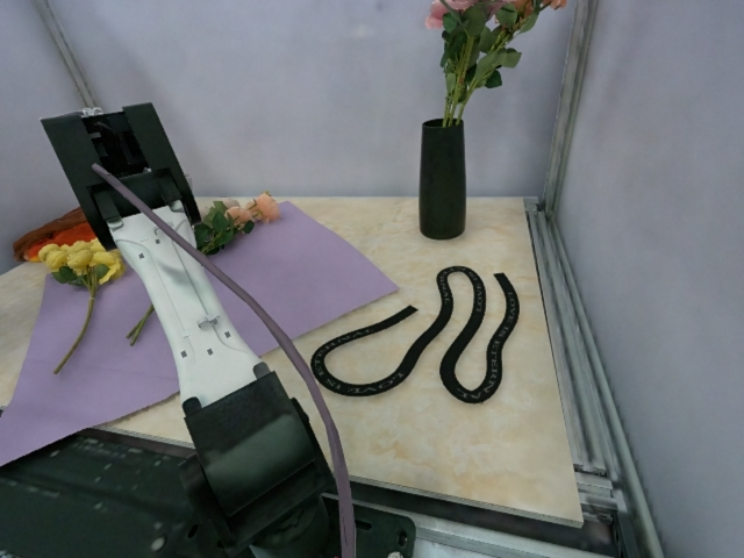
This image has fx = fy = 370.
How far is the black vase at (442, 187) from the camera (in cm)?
68.2
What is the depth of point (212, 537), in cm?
31.8
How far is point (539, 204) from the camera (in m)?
0.887
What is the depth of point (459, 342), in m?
0.496
